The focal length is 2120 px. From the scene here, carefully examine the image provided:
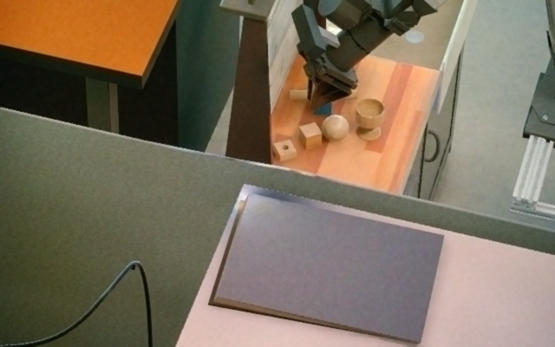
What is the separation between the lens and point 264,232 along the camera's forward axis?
3.132 meters

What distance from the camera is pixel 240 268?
3.083 meters

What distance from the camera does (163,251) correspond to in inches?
136.52

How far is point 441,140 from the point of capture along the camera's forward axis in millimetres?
4060

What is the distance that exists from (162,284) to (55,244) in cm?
19.2

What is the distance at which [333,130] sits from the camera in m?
3.490

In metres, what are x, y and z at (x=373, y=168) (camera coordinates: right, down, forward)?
(0.157, -0.008, 3.477)

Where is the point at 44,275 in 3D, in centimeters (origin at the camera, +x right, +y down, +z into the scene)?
(-39.8, 17.4, 362.8)

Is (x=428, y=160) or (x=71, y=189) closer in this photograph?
(x=71, y=189)

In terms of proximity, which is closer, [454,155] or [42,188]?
[42,188]

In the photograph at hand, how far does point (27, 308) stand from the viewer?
371.6 cm

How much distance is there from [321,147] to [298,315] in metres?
0.544

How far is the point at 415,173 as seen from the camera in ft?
12.350

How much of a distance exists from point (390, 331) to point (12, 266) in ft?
2.892

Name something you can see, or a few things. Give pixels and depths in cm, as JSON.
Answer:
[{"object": "square block", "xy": [286, 149], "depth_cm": 349.5}, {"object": "pale wooden egg cup", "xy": [367, 124], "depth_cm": 348.8}, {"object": "wooden cube", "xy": [309, 136], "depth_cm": 348.2}, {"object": "laptop", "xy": [264, 242], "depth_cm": 311.9}]

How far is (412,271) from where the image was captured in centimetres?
308.8

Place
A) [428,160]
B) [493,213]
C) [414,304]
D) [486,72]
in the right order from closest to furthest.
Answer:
[414,304] < [428,160] < [493,213] < [486,72]

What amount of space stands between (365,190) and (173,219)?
1.192ft
